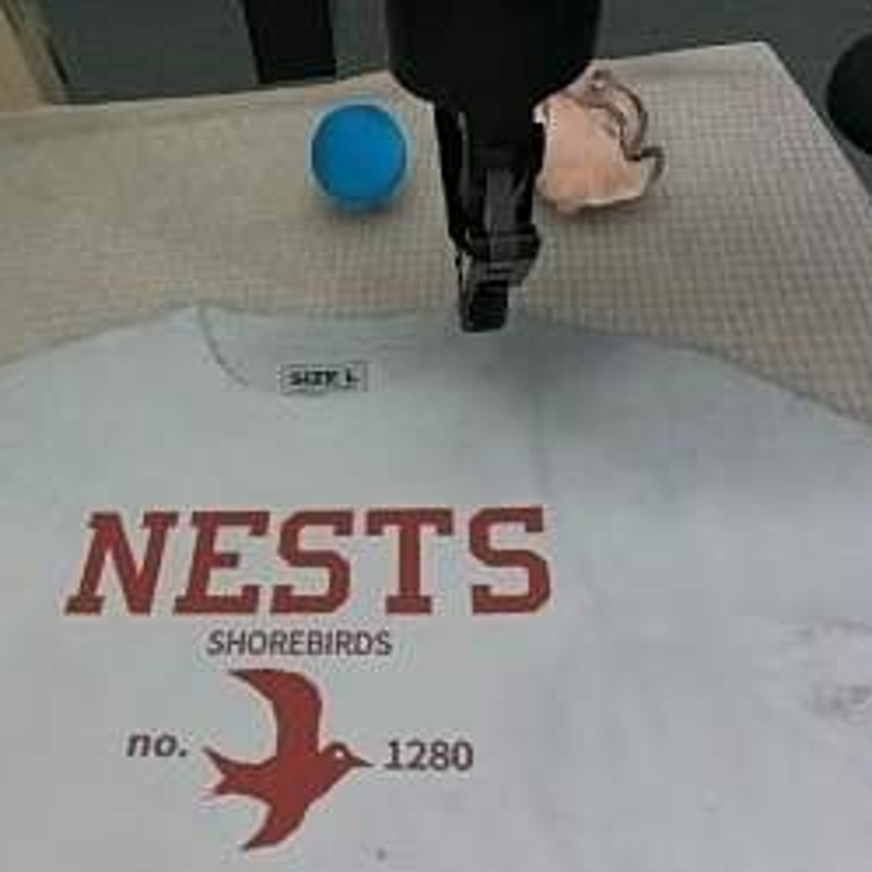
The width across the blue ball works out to 6.1 cm.
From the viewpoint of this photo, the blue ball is 51.1 cm away.
